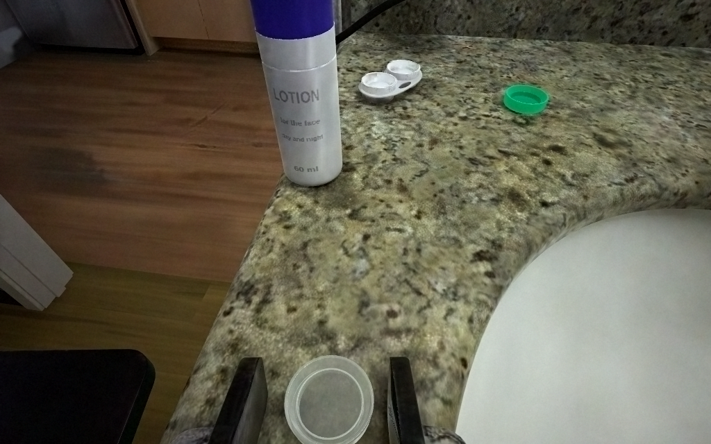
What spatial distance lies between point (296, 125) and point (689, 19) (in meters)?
0.409

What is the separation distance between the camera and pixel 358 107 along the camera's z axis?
11.22 inches

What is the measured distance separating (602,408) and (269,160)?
5.143ft

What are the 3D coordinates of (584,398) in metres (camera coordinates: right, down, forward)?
(0.151, 0.116, 0.241)

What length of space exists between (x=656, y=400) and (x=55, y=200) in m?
1.880

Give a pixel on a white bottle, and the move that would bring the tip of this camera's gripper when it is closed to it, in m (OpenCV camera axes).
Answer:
(307, 109), offset (-0.013, -0.111, 0.046)

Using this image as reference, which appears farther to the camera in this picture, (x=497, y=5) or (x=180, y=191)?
(x=180, y=191)

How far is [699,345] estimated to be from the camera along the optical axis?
26.2 centimetres

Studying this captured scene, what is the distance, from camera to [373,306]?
0.536 feet

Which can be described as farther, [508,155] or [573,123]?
[573,123]

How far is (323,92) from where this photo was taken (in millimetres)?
179

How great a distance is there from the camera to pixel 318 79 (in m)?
0.173

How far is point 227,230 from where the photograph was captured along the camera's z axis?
1.359m

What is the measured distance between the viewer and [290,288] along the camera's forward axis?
0.170 m

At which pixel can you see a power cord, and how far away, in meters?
(348,31), 0.345 meters

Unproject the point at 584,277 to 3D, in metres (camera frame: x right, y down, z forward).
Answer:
(0.153, 0.037, 0.246)

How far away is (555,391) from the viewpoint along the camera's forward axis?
234mm

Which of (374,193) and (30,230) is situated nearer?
(374,193)

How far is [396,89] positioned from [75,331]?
1.225 m
